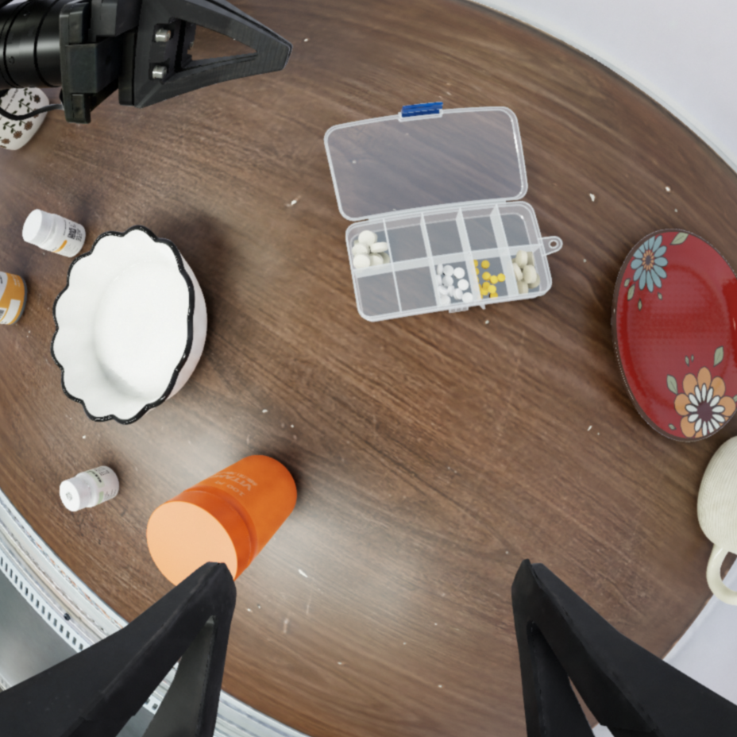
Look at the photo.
<question>Looking at the image, is the red floral dish @ (704, 350) situated on the gripper's left or right?</question>
<answer>right</answer>
<question>Looking at the image, is the orange bottle @ (256, 476) situated on the gripper's left or right?</question>
<answer>left</answer>
<question>Looking at the image, is the white scalloped bowl @ (109, 320) situated on the gripper's left or right?</question>
<answer>left</answer>
<question>Looking at the image, is the clear plastic pill organizer @ (426, 154) situated on the gripper's left or right?</question>
<answer>right</answer>
<question>Looking at the image, is the small white pill bottle @ (106, 490) situated on the gripper's left or right?</question>
<answer>left</answer>
<question>Looking at the image, is the spot at pixel (570, 75) situated on the gripper's left or right?</question>
<answer>right</answer>
<question>In the wrist cam view, is the white scalloped bowl @ (109, 320) up or down from where the gripper points, and by how much? Measure in cm. Leave out the unit. Use signs: + is down.</question>
<answer>-1.6</answer>
<question>What's the image-vertical offset of the red floral dish @ (704, 350) from the gripper's line in the wrist camera? Measure in cm. Leave out the unit. Use signs: + is down.</question>
<answer>-1.8</answer>
